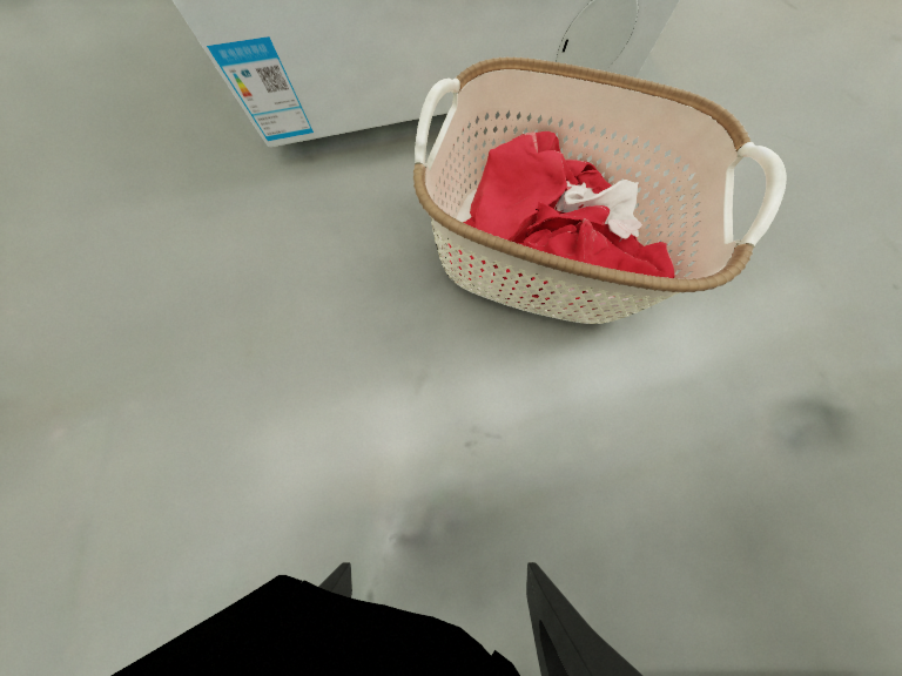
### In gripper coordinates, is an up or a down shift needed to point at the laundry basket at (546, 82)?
up

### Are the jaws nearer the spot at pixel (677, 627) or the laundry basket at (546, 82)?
spot at pixel (677, 627)

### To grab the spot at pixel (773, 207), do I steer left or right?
right

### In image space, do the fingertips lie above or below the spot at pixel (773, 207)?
below

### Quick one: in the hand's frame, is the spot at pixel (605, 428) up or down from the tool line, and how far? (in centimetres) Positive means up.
-5.0

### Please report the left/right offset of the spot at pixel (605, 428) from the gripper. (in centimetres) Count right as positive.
18.5

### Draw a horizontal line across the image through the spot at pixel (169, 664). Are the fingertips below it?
no

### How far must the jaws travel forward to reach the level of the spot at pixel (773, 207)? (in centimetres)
14.3

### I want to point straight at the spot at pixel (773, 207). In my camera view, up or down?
up

